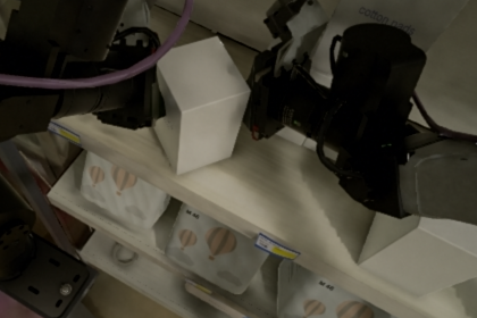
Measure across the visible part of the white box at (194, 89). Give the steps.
True size ≈ 17.0 cm
Endpoints: (179, 46), (219, 160)
Apparent size = sqrt((219 - 179)^2 + (160 - 46)^2) = 121 px
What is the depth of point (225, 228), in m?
0.81
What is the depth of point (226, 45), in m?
0.70
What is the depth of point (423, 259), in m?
0.45
